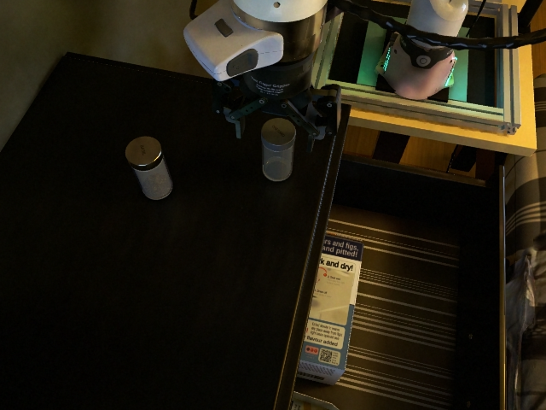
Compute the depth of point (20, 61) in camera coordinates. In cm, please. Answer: roughly 68.9 cm
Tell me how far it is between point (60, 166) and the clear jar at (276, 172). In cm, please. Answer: roughly 31.6 cm
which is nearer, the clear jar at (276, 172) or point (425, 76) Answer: the clear jar at (276, 172)
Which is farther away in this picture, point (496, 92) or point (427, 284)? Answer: point (496, 92)
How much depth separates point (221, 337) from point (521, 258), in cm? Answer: roughly 71.6 cm
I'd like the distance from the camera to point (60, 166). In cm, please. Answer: roughly 67.4 cm
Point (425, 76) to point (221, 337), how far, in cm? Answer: roughly 77.2 cm
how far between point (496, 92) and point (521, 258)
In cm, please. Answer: roughly 46.1 cm
